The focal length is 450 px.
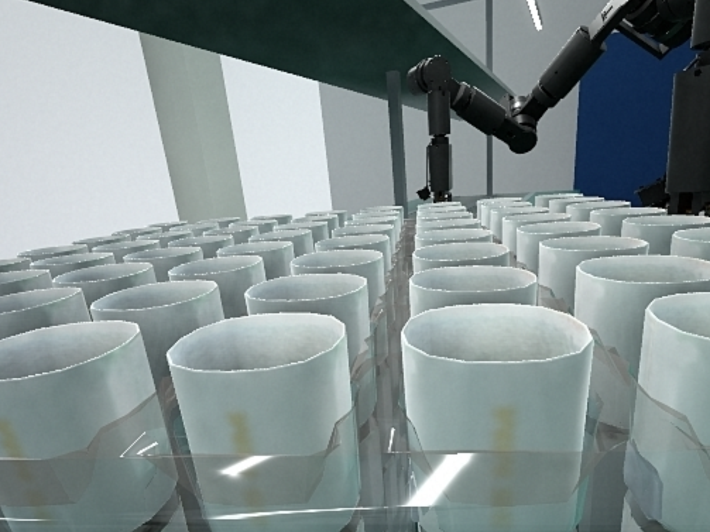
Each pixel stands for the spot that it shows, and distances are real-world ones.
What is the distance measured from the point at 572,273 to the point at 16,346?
0.13 metres

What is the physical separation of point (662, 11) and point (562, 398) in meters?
1.04

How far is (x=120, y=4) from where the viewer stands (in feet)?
2.84

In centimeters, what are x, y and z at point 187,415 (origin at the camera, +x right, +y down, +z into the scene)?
(-2.6, 2.4, 7.0)

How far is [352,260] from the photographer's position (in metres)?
0.16

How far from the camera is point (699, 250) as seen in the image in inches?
4.82

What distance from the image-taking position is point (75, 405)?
7.4cm

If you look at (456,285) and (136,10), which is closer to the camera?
(456,285)

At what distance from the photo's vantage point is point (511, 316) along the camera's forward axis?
0.270 feet

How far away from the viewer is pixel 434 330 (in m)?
0.08

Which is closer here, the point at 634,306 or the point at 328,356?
the point at 328,356

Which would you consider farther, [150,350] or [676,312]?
[150,350]

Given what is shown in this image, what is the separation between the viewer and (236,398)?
65 mm

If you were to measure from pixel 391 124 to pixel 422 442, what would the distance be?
5.267 feet

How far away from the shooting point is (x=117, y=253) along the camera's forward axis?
22.1 cm

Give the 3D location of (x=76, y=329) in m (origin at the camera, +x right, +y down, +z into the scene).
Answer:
(-0.058, 0.014, 0.097)

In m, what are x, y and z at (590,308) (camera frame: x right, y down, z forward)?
(0.054, 0.010, 0.097)

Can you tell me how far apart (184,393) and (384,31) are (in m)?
1.19

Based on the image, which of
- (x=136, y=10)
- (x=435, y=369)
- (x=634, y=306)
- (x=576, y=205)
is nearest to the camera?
(x=435, y=369)

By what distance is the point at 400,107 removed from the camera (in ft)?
5.19

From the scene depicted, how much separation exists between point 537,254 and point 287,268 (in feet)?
0.31

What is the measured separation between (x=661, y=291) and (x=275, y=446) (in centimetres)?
8.0

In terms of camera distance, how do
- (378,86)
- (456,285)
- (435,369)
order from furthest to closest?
(378,86)
(456,285)
(435,369)
